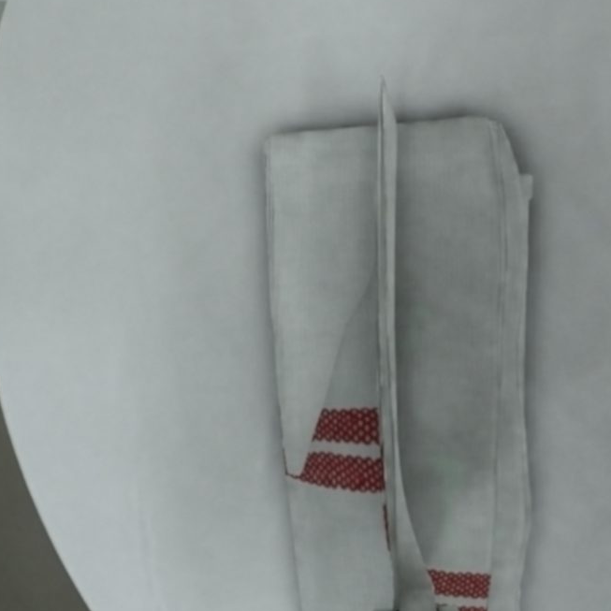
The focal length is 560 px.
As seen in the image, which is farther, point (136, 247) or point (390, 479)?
point (136, 247)

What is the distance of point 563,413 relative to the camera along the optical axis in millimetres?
153

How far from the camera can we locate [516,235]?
5.72 inches

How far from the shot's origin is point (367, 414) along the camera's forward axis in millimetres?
161

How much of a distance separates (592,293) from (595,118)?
0.052m

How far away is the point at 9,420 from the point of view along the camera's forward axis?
0.225 metres

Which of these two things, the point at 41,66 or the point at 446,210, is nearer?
the point at 446,210

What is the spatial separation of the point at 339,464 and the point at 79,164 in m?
0.144

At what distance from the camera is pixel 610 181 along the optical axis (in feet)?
0.465

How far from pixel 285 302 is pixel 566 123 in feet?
0.324

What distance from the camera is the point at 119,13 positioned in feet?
0.614

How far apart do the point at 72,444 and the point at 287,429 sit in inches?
3.96

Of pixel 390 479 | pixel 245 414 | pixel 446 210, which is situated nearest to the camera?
pixel 390 479

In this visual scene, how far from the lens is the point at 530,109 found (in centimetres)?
14.7

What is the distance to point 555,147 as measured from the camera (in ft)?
0.478

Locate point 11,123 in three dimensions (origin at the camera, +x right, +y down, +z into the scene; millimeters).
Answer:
(-127, -75, 209)

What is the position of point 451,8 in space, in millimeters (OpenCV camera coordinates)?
(42, -91, 150)

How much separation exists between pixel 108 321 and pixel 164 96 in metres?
0.083

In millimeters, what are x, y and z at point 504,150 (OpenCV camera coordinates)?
(54, -43, 142)

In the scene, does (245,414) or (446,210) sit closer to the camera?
(446,210)

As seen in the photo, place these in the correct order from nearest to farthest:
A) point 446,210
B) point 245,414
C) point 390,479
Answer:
point 390,479 → point 446,210 → point 245,414

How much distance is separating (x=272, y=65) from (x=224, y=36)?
0.88 inches

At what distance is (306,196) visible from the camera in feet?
0.523
